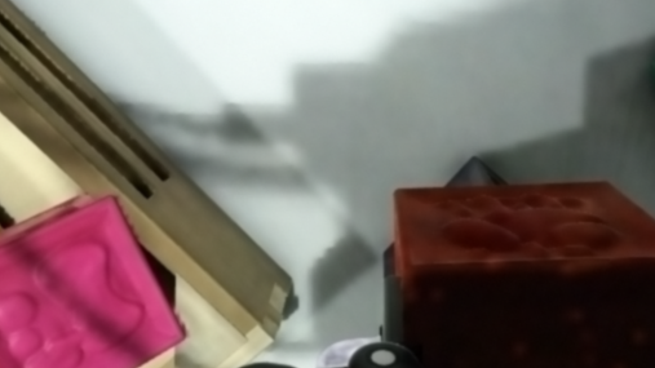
To line the hand up with the pink block @ [53, 306], how far left or right, and how far up or down (millimeters)? Number only. Positive means right and down. -> [-130, 21]
how far do the fingers have to go forward to get to the pink block @ [53, 306]
In millimeters, please. Number only. -> 42
